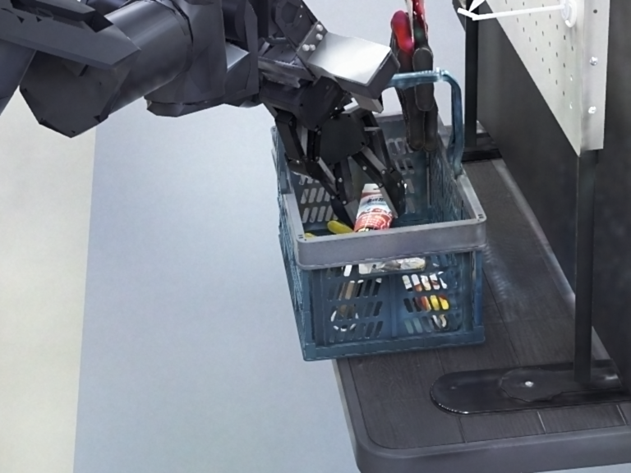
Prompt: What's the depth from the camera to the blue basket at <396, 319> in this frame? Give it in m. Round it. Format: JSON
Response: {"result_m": 1.8}

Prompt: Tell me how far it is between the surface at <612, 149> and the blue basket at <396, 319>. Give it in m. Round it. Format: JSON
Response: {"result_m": 0.3}

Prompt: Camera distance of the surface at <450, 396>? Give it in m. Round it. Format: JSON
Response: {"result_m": 1.7}

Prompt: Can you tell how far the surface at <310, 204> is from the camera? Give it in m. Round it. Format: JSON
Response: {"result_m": 2.0}

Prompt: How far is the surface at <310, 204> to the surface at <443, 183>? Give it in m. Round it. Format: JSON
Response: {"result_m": 0.2}

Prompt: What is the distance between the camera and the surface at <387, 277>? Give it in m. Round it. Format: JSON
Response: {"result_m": 1.8}

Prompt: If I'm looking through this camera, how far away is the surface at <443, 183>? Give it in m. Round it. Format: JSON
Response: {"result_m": 2.0}

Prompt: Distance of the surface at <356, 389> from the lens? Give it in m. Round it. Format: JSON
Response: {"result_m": 1.8}

